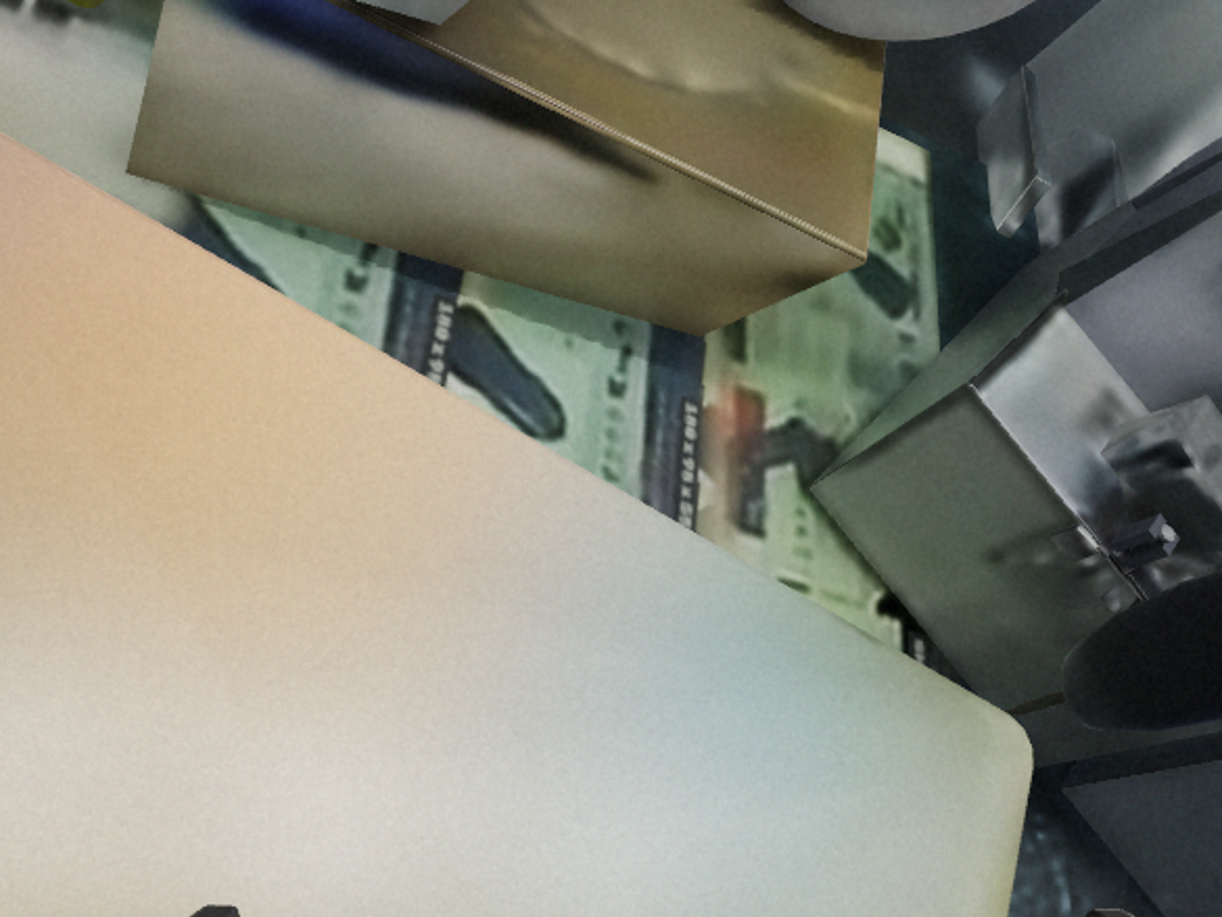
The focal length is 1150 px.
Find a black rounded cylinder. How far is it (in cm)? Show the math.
Position in the image: (1152, 675)
Edge pixels: (1174, 587), (1219, 720)
Span in pixels = √((1219 − 1174)² + (720 − 587)²) = 140 px
True span ≈ 3.6 cm
Distance = focal length × true span ÷ span in pixels = 1150 × 3.6 ÷ 140 = 29.6 cm
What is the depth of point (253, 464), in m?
0.226
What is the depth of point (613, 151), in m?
0.303
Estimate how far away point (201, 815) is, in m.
0.199
